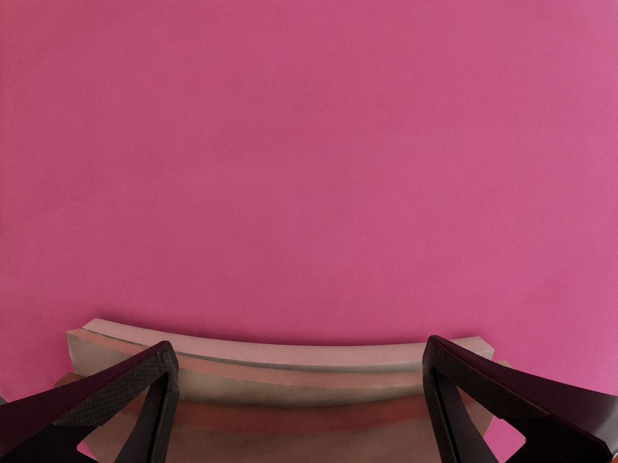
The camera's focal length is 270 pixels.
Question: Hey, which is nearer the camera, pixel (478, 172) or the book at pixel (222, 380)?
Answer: the book at pixel (222, 380)

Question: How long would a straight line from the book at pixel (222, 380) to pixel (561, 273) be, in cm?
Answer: around 23.5 cm

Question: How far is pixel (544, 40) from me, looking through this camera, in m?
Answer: around 0.116 m

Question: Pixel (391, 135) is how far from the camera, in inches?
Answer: around 4.9 in

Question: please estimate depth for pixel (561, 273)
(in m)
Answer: around 0.141 m

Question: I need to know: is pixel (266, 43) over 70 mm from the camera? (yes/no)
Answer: yes

